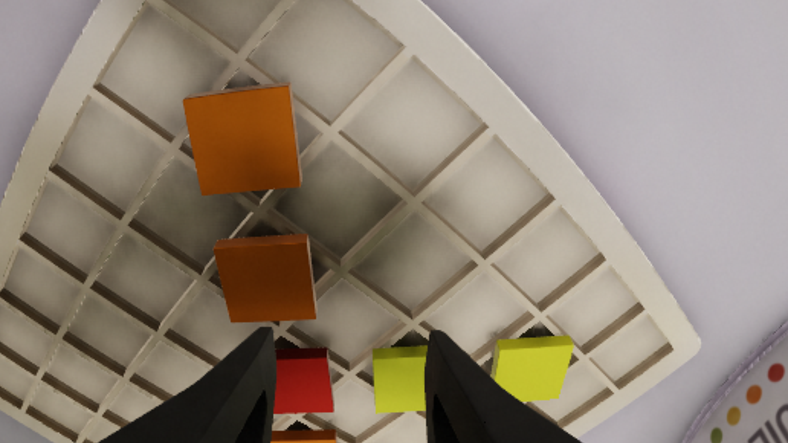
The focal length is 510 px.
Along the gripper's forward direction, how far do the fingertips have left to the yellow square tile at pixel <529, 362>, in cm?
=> 2.9cm
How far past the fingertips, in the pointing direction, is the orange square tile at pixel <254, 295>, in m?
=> 0.027m
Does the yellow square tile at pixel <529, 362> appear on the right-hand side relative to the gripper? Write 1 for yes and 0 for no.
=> 1
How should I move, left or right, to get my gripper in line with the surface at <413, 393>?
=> right
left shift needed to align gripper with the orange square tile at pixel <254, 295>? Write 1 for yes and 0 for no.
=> 1
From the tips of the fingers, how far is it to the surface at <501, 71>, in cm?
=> 7.9cm
